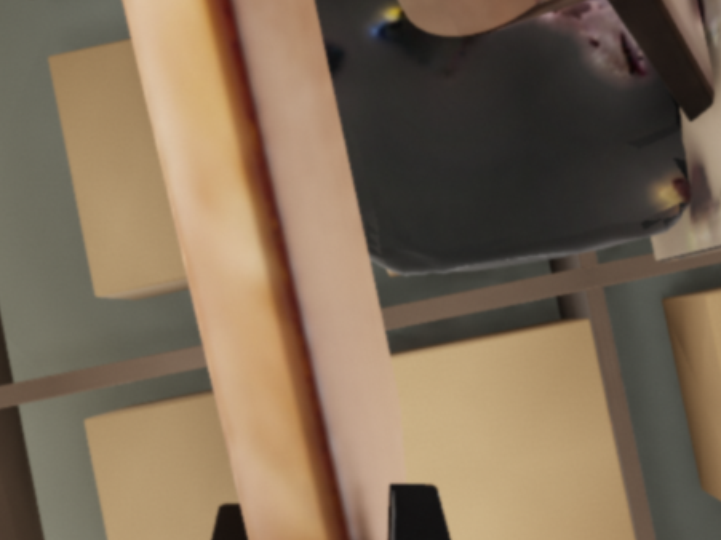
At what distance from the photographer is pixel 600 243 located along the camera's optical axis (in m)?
0.984

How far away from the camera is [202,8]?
0.177 metres

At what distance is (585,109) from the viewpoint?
944mm

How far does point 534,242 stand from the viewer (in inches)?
37.77

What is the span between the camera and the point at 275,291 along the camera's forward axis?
18.2cm

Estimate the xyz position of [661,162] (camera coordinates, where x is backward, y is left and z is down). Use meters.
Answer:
(-0.963, -0.205, -0.074)

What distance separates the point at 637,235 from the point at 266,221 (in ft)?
2.722

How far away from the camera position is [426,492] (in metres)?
0.213

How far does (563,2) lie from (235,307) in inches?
25.64

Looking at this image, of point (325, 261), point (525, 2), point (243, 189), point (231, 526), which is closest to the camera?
point (243, 189)

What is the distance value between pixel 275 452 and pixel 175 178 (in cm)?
3.9

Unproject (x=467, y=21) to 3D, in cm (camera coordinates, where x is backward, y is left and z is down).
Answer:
(-77.7, -5.9, -13.7)

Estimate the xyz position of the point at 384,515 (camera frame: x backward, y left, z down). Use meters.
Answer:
(-0.273, -0.005, 0.048)

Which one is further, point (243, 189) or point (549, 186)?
point (549, 186)

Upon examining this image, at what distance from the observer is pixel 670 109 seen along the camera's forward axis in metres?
0.951

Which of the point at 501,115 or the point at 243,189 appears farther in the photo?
the point at 501,115

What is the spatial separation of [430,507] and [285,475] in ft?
0.106

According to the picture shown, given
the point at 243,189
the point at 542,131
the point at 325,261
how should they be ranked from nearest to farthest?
the point at 243,189
the point at 325,261
the point at 542,131

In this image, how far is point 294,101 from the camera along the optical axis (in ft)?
0.865

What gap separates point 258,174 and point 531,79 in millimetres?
781

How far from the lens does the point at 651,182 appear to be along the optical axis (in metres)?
0.962

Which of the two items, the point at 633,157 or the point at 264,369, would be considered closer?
the point at 264,369

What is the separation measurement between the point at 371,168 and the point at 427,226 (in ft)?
0.178
